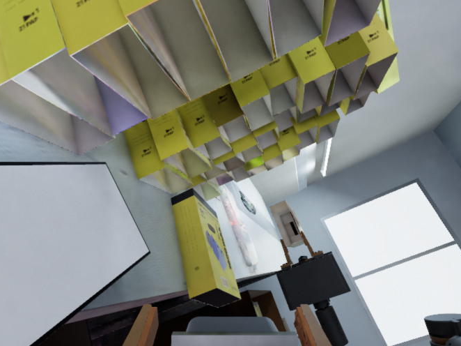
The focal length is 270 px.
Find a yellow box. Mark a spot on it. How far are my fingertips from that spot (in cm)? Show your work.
Where the fingertips would meet: at (225, 315), depth ≈ 14.4 cm
Yellow box: at (205, 250), depth ≈ 41.4 cm
Forward = object depth - fingertip depth = 41.4 - 14.4 = 27.0 cm
Right of the fingertips ≈ -2.5 cm
Down from the fingertips ≈ 1.4 cm
Straight-line distance = √(forward² + right² + down²) = √(27.0² + (-2.5)² + 1.4²) = 27.2 cm
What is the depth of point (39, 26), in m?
0.18
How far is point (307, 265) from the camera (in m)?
0.63
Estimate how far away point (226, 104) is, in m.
0.40
